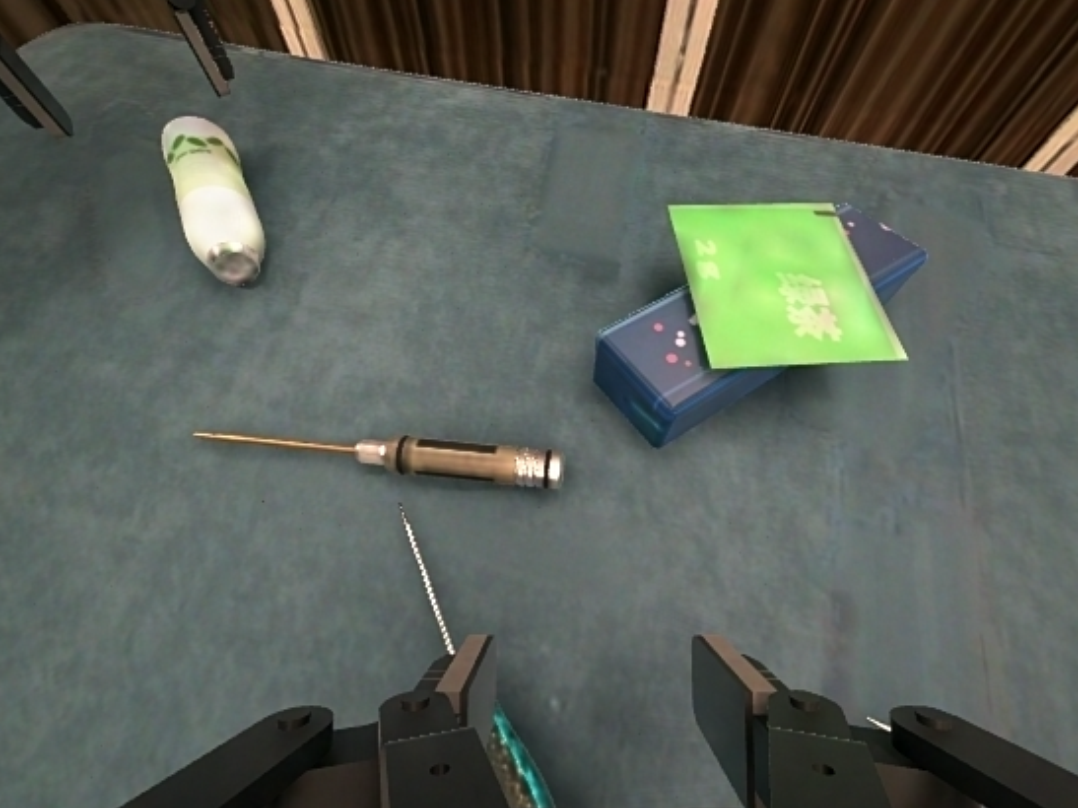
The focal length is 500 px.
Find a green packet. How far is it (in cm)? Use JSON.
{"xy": [777, 310], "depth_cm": 21.9}
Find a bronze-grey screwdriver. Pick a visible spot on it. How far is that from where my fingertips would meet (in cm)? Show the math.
Where the fingertips would meet: pixel (594, 679), depth: about 12.8 cm
Bronze-grey screwdriver: pixel (473, 464), depth: about 21.9 cm
Forward = object depth - fingertip depth = 21.9 - 12.8 = 9.1 cm
Right of the fingertips: about -4.7 cm
Down from the fingertips: about -5.0 cm
Distance = sqrt(forward^2 + right^2 + down^2) = sqrt(9.1^2 + (-4.7)^2 + (-5.0)^2) = 11.4 cm
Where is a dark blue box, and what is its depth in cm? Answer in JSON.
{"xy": [615, 389], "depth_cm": 23.7}
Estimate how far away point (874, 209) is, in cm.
31.2
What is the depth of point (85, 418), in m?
0.246
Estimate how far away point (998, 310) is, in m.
0.278
